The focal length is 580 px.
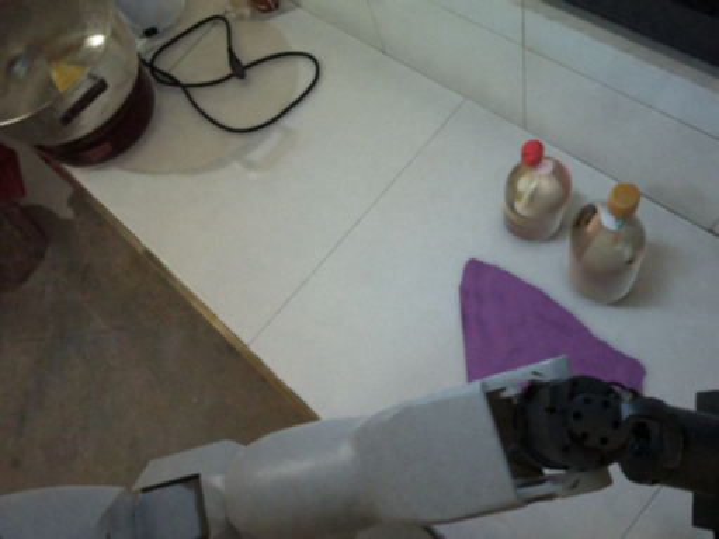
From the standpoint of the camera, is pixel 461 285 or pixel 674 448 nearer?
pixel 674 448

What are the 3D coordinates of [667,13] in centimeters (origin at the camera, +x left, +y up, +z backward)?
(-26.7, 22.2, -50.6)

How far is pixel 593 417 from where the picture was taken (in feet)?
1.251

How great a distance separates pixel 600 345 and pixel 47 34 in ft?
4.061

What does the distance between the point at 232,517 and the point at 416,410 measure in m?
0.222

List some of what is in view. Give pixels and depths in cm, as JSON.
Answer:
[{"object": "bottle", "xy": [523, 212], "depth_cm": 82.2}, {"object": "black rectangular box", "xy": [652, 45], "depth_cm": 56.0}, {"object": "jug", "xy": [617, 243], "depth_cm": 70.9}, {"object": "black power cord", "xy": [236, 66], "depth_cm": 119.9}]

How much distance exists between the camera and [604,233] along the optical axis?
71.0 cm

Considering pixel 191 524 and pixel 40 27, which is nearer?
pixel 191 524

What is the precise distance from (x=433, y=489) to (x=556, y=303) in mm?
523

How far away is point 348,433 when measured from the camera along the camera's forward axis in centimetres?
48.6

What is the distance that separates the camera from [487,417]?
0.416 metres

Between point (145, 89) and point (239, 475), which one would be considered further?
point (145, 89)

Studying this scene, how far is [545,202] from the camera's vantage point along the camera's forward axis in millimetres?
789

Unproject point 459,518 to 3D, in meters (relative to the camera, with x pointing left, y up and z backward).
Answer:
(-0.072, -0.178, -0.418)

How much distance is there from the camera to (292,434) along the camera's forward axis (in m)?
0.530

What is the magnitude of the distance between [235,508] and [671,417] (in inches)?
14.57

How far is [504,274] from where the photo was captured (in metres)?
0.915

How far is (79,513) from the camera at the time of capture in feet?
1.486
